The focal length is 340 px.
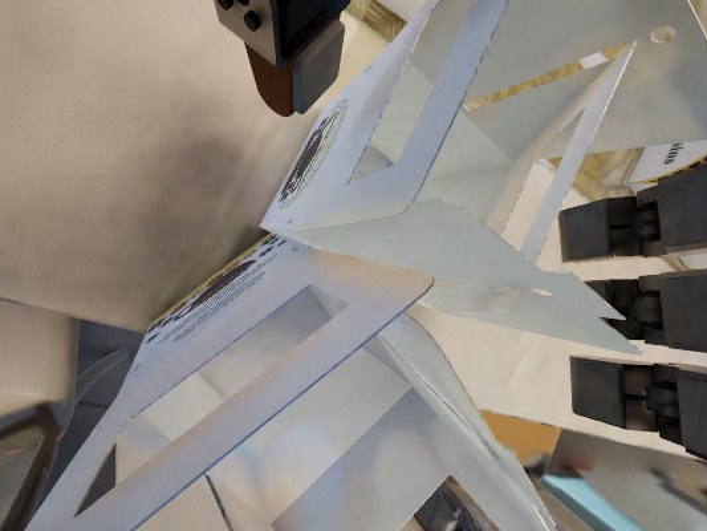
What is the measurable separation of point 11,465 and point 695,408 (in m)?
0.595

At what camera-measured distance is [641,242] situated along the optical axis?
162 mm

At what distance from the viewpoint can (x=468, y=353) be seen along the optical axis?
1.160ft

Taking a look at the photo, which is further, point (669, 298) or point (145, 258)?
point (145, 258)

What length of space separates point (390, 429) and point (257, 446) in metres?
0.098

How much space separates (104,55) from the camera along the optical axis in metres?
0.200

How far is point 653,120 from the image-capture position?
0.130 metres

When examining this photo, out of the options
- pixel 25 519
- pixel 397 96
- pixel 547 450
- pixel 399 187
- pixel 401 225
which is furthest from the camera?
pixel 547 450

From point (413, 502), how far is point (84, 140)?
263 mm

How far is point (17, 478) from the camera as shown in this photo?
367mm

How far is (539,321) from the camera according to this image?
0.128 metres

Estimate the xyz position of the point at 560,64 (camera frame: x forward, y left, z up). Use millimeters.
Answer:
(128, -77, 75)

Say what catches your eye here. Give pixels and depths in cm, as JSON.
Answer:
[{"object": "gift box", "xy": [458, 177], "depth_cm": 24.9}]

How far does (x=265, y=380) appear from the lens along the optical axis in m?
0.067

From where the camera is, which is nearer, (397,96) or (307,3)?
(307,3)

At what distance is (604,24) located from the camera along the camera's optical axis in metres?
0.107

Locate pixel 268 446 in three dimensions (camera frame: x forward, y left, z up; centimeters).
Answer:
(21.7, 5.5, -11.6)

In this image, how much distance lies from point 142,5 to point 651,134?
27.6 centimetres
